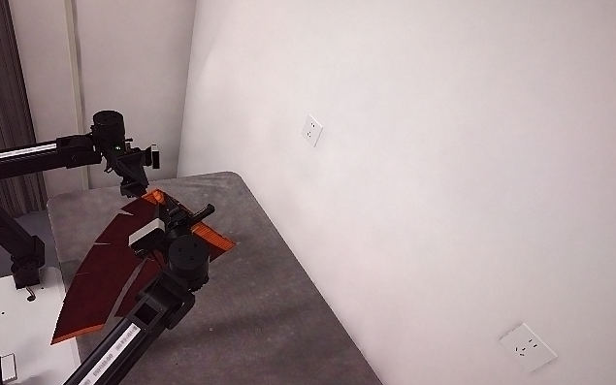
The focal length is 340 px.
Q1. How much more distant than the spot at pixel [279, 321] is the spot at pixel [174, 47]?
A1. 643 millimeters

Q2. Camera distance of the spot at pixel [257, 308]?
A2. 1204 millimeters

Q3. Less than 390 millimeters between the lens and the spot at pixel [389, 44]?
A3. No

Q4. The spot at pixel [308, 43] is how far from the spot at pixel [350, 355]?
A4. 1080 millimeters

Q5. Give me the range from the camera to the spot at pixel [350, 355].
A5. 1185 millimeters

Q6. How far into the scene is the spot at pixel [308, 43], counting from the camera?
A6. 1166 millimeters

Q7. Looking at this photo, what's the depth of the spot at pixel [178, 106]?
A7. 2088 millimeters

